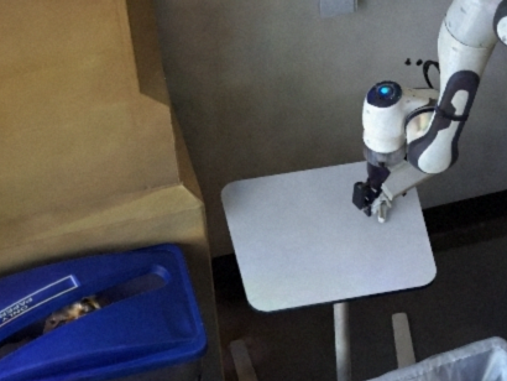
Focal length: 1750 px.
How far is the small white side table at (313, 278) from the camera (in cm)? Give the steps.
Actual size ≈ 40.2 cm
Opposite edges: (246, 296), (431, 249)
Size in the image = √((431 − 246)² + (296 − 249)²) = 191 px
Distance from the camera = focal length × actual size ÷ size in the image = 1750 × 40.2 ÷ 191 = 368.3 cm
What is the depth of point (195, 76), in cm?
378.1
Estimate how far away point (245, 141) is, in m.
4.00
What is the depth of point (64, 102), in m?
3.30
